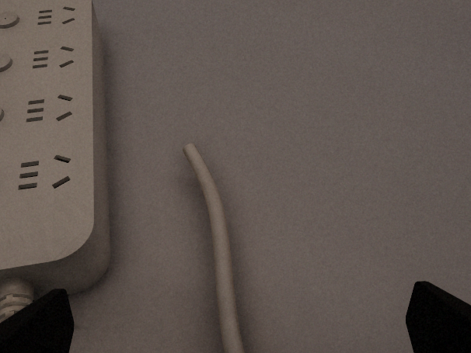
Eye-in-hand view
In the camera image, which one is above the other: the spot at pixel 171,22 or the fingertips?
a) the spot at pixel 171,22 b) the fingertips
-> a)
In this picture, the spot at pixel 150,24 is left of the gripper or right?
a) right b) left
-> b)
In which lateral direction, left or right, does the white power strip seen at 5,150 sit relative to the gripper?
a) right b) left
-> b)
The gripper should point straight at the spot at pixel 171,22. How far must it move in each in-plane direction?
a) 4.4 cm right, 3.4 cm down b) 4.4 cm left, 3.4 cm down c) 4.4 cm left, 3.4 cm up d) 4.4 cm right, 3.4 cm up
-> c)
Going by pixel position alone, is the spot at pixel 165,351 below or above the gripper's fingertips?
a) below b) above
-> a)
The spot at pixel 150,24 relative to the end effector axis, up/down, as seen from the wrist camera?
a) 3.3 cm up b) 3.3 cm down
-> a)
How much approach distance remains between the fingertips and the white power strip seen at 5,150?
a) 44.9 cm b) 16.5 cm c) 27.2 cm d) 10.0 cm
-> d)
